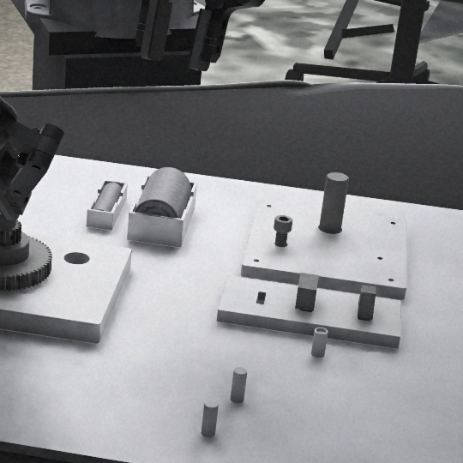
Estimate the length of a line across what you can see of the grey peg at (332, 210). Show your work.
True span ≈ 4.4 cm
Edges: (329, 234), (338, 172)
Span in pixels = √((338 − 329)² + (234 − 172)²) = 63 px
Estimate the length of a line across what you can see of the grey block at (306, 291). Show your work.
True span ≈ 2.6 cm
Edges: (304, 311), (309, 273)
Span in pixels = √((309 − 304)² + (311 − 273)²) = 38 px
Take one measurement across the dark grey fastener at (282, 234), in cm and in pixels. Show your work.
True span ≈ 2.2 cm
Edges: (282, 215), (282, 246)
Span in pixels = 246 − 215 = 31 px
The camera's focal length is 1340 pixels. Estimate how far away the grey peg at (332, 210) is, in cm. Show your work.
Depth = focal length × true span ÷ span in pixels = 1340 × 4.4 ÷ 63 = 93.6 cm
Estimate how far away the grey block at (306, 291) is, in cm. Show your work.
Depth = focal length × true span ÷ span in pixels = 1340 × 2.6 ÷ 38 = 91.7 cm
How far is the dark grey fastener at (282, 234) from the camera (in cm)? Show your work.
Depth = focal length × true span ÷ span in pixels = 1340 × 2.2 ÷ 31 = 95.1 cm
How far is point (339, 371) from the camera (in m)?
0.80
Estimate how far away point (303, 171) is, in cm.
107.8
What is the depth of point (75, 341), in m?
0.81
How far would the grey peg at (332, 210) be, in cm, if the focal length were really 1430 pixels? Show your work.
Depth = focal length × true span ÷ span in pixels = 1430 × 4.4 ÷ 63 = 99.9 cm
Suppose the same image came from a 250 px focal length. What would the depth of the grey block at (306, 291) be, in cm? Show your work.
Depth = focal length × true span ÷ span in pixels = 250 × 2.6 ÷ 38 = 17.1 cm
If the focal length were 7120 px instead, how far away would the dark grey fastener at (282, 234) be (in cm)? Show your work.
Depth = focal length × true span ÷ span in pixels = 7120 × 2.2 ÷ 31 = 505.3 cm
